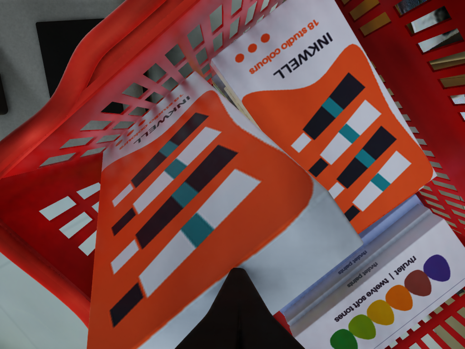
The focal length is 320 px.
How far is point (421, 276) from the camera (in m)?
0.357
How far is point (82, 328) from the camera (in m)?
1.024
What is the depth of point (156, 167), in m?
0.198
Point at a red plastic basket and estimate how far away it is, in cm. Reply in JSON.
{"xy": [106, 79], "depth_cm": 16.8}
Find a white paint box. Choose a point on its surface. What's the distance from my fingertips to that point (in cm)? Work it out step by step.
Where the fingertips would meet: pixel (237, 282), depth: about 11.1 cm
White paint box: pixel (339, 274), depth: about 38.0 cm
Forward = object depth - fingertip depth = 38.0 - 11.1 = 26.9 cm
Right of the fingertips: about 12.6 cm
Down from the fingertips: about 8.2 cm
Distance = sqrt(forward^2 + right^2 + down^2) = sqrt(26.9^2 + 12.6^2 + 8.2^2) = 30.8 cm
